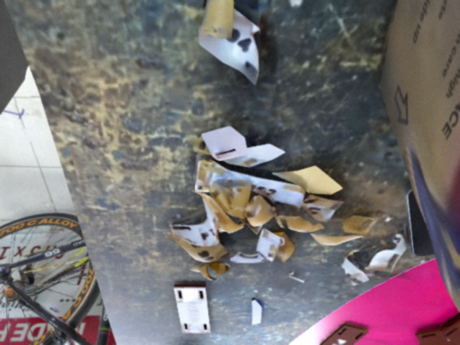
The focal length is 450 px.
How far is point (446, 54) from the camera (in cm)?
17.7
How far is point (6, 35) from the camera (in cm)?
61.8
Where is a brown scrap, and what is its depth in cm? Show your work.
Pixel: (231, 197)
Edge pixels: (211, 195), (247, 202)
Size in pixels = √((247 − 211)² + (202 − 195)²) = 37 px
Real size ≈ 2.7 cm
Distance = focal length × real size ÷ size in pixels = 450 × 2.7 ÷ 37 = 32.8 cm
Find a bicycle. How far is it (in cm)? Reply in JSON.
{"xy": [91, 287], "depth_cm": 150.8}
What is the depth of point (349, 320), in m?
0.44
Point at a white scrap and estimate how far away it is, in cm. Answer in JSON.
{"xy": [240, 258], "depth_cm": 36.4}
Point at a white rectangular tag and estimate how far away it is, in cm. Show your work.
Pixel: (192, 296)
Edge pixels: (178, 312), (207, 309)
Size in pixels = √((207 − 178)² + (312 − 309)²) = 29 px
Real size ≈ 2.8 cm
Distance = focal length × real size ÷ size in pixels = 450 × 2.8 ÷ 29 = 43.4 cm
